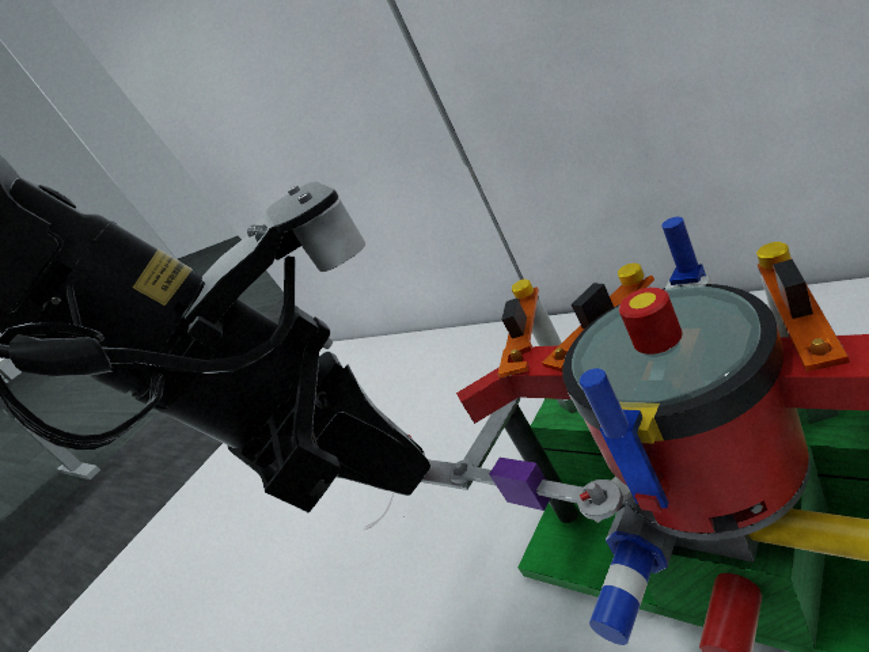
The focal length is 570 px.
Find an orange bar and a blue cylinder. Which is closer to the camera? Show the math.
Orange bar: at (809, 325), depth ~ 21.0 cm
Blue cylinder: at (625, 584), depth ~ 23.4 cm
Comparison: 21.0 < 23.4
Closer to the camera: orange bar
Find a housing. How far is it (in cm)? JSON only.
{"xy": [632, 530], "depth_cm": 24.6}
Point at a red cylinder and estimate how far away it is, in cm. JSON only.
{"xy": [736, 599], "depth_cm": 23.3}
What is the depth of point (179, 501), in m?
0.668
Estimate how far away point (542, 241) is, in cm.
55.0
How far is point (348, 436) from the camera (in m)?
0.276
